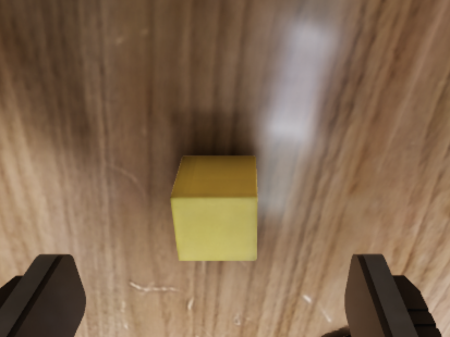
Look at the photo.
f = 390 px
1. how far left or right do the fingers have to go to be in line with the yellow block
Measure in mm.
right by 2mm
2. The distance from the gripper fingertips to the spot at (x=193, y=286) is what, in mm?
71mm
3. Is the spot at (x=418, y=213) further left than the gripper is?
no
4. how far do the fingers have to go forward to get to the yellow block
Measure in mm.
20mm
